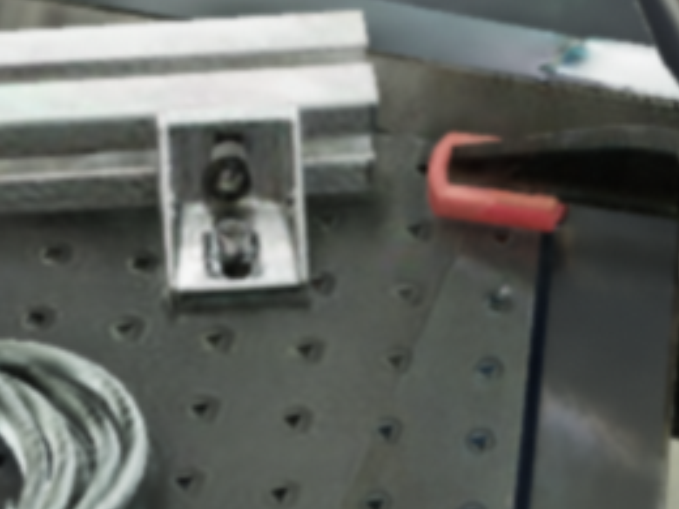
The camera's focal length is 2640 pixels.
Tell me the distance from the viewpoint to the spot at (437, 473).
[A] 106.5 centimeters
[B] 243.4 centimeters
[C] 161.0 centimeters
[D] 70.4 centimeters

[D]

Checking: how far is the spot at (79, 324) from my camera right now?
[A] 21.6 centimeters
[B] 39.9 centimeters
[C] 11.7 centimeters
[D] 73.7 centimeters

[D]

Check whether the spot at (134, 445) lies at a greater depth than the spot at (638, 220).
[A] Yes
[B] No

[B]

